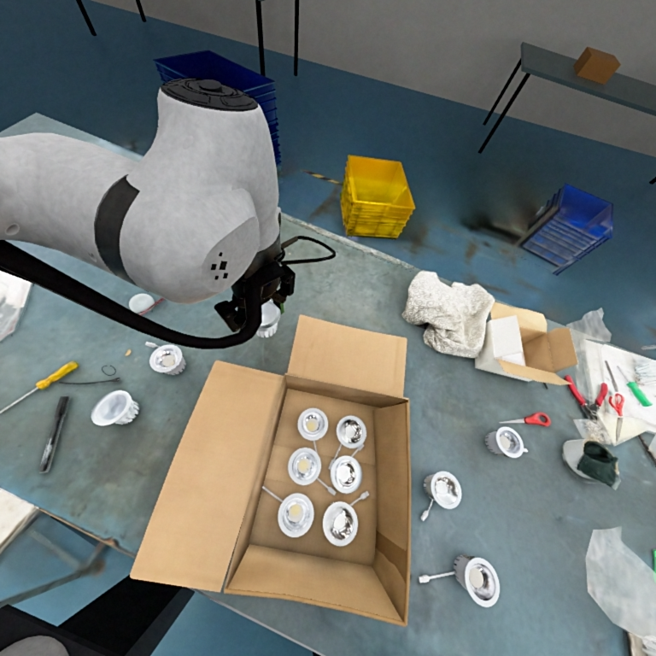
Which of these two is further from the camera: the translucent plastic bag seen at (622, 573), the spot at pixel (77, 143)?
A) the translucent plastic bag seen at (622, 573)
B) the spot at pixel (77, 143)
A
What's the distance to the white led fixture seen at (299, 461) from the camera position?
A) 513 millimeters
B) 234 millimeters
A
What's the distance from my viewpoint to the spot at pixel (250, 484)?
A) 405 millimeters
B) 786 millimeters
A
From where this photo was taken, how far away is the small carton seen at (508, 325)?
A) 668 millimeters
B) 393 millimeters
A
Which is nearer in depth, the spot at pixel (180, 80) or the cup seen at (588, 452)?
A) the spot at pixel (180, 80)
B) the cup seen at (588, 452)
A
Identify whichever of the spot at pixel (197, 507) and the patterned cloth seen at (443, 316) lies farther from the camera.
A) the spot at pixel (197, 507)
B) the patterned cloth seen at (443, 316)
B
